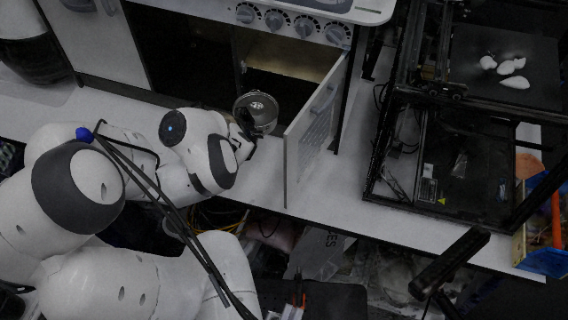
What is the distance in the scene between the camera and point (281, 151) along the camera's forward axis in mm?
1430

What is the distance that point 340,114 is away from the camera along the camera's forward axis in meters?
1.26

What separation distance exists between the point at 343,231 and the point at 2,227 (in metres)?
0.94

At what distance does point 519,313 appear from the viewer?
2.02m

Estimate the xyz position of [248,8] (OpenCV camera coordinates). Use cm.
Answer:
(-8.3, -34.9, 106.3)

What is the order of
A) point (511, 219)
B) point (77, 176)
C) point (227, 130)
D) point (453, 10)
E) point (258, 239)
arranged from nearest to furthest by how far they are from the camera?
point (77, 176) < point (227, 130) < point (453, 10) < point (511, 219) < point (258, 239)

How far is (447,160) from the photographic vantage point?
131.8cm

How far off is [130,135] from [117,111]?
915 millimetres

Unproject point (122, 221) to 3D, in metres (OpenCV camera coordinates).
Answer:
(-0.669, 0.255, 1.905)

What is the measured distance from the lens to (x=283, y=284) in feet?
3.85

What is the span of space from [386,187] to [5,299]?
1074 millimetres

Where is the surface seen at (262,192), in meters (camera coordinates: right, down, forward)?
(-0.064, 0.095, 1.351)

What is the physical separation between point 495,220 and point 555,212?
146 mm

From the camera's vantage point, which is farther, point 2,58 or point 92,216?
point 2,58

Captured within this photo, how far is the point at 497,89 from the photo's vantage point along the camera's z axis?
99.3cm

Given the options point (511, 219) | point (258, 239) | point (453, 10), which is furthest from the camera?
point (258, 239)

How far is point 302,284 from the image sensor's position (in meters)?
1.17

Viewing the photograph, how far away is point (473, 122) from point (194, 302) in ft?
3.56

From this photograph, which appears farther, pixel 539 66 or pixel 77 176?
pixel 539 66

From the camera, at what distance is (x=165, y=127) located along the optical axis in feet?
2.81

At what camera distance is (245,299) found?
0.71m

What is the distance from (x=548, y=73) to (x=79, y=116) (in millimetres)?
1343

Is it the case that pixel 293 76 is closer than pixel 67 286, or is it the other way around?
pixel 67 286
